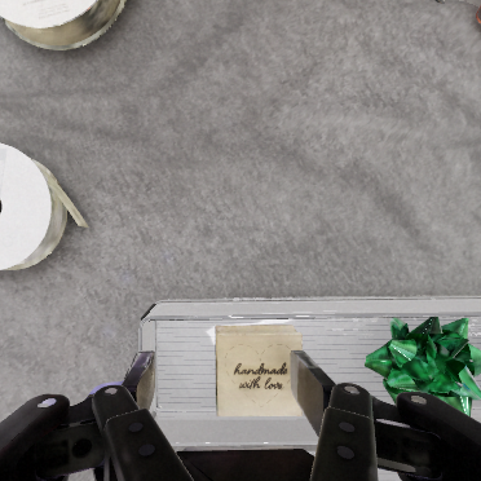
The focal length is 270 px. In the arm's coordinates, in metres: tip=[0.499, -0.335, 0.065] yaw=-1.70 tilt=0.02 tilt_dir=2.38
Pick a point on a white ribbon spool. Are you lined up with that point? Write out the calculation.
White ribbon spool: pixel (30, 219)
Going straight down, the gripper lands at: (220, 355)
Error right in the picture ≈ -0.120 m
Error up in the picture ≈ 0.081 m
Picture right, in the arm's axes = (cos(yaw), sin(yaw)) = (cos(-1.70), sin(-1.70)) = (-0.129, -0.992)
Picture up, in the arm's axes = (-sin(yaw), cos(yaw)) = (0.992, -0.129)
Move = error right × picture right + error up × picture up = -0.120 × (-0.129, -0.992) + 0.081 × (0.992, -0.129) = (0.096, 0.109) m
Goal = tip + move = (0.499, -0.335) + (0.096, 0.109) = (0.595, -0.226) m
Distance to move = √(0.096² + 0.109²) = 0.145 m
Lined up (within 0.02 m)? 0.145 ≥ 0.02, so no
